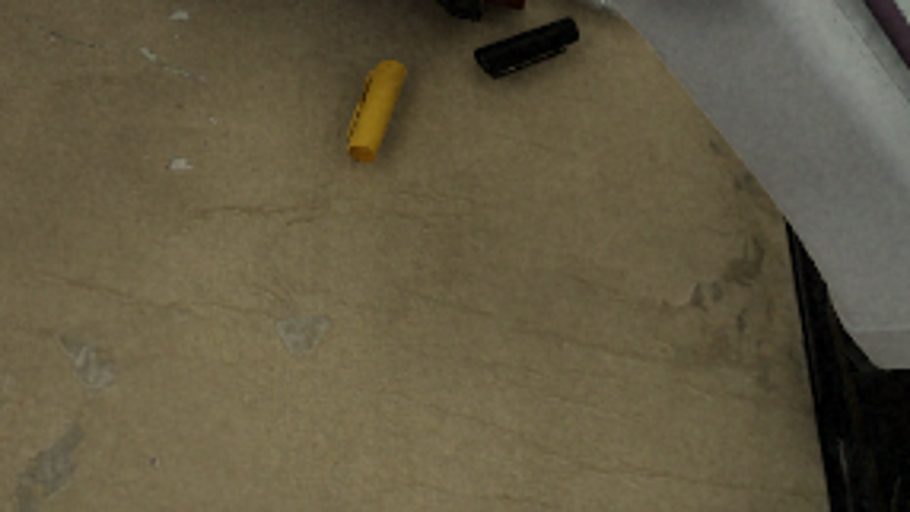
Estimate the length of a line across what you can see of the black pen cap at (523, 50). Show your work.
Physical size ≈ 4.2 cm
Opposite edges: (480, 66), (578, 30)
Size in the image = √((578 - 480)² + (66 - 30)²) = 104 px
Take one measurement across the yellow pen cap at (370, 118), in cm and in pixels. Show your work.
Physical size ≈ 4.1 cm
Opposite edges: (356, 160), (392, 60)
Size in the image = √((392 - 356)² + (160 - 60)²) = 106 px
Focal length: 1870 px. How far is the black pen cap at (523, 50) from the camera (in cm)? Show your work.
Depth = focal length × physical size / size in the image = 1870 × 4.2 / 104 = 75.5 cm
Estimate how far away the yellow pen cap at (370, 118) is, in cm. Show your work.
Depth = focal length × physical size / size in the image = 1870 × 4.1 / 106 = 72.3 cm
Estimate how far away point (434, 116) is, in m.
0.721
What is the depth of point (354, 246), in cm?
68.0
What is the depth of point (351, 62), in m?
0.732
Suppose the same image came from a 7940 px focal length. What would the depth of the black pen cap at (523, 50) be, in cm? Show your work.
Depth = focal length × physical size / size in the image = 7940 × 4.2 / 104 = 320.7 cm
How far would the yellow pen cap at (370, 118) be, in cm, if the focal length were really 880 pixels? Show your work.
Depth = focal length × physical size / size in the image = 880 × 4.1 / 106 = 34.0 cm
